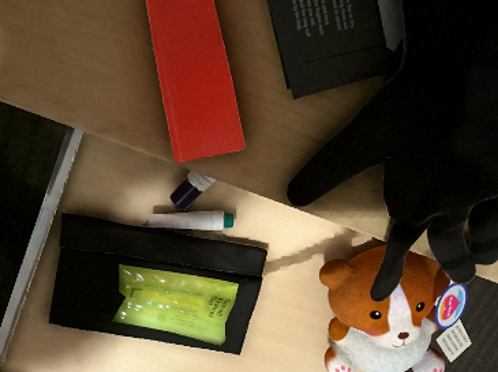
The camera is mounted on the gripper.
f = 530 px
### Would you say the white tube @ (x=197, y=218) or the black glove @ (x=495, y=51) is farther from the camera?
The white tube.

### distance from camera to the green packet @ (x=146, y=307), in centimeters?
44.6 cm.

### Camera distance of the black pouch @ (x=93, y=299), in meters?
0.445 m.

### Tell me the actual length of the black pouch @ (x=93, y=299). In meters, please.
0.169 m.

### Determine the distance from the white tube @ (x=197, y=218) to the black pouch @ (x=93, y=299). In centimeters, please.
11.3 cm.

